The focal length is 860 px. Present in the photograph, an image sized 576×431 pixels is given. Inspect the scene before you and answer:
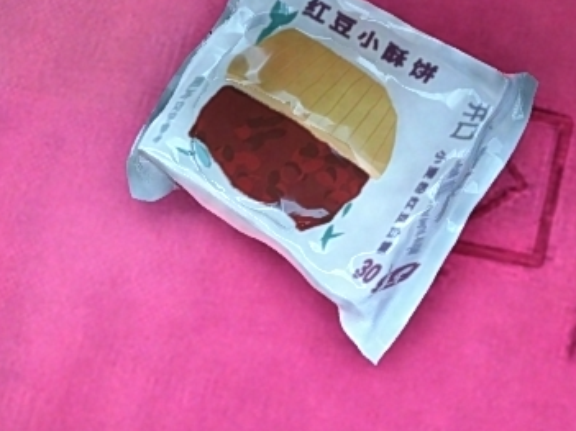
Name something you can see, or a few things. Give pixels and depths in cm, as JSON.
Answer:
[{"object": "wrapped pastry", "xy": [368, 192], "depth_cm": 25.1}]

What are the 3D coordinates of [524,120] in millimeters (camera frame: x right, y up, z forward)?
(71, 29, 254)

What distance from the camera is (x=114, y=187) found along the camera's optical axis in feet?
0.938

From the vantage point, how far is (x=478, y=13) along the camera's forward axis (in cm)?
28.8

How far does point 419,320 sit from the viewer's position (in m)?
0.263

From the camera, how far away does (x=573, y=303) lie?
26.0 centimetres

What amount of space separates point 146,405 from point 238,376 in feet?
0.097

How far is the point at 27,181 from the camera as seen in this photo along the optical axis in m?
0.290

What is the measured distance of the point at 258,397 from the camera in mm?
263

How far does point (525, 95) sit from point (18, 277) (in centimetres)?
16.9

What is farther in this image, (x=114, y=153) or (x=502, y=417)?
(x=114, y=153)

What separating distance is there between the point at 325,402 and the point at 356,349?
0.019 m

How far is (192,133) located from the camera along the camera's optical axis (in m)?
0.257

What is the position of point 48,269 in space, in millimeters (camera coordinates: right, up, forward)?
(-76, -18, 281)

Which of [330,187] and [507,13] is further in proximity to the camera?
[507,13]

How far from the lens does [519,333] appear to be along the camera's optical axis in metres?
0.259

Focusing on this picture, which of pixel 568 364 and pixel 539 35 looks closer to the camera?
pixel 568 364

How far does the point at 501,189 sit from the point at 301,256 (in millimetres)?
73
